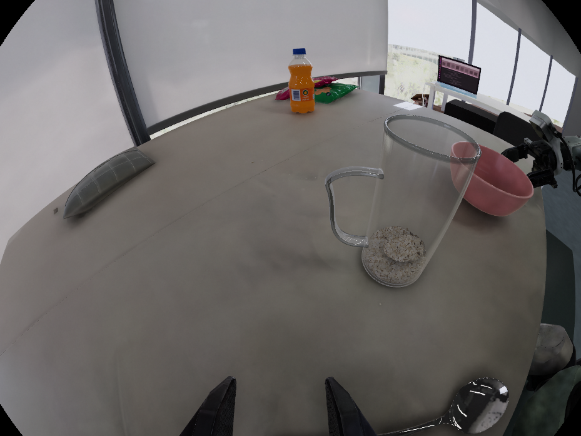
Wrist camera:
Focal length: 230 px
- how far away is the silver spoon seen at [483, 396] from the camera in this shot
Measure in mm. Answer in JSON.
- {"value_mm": 92}
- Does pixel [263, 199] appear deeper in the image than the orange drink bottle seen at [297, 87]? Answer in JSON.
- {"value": false}
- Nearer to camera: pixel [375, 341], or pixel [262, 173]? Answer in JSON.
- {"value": "pixel [375, 341]"}
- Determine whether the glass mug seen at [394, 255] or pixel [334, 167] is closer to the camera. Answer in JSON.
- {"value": "glass mug seen at [394, 255]"}
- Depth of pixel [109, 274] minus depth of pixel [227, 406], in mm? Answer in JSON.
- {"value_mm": 140}
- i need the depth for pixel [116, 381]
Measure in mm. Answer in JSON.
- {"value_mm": 124}
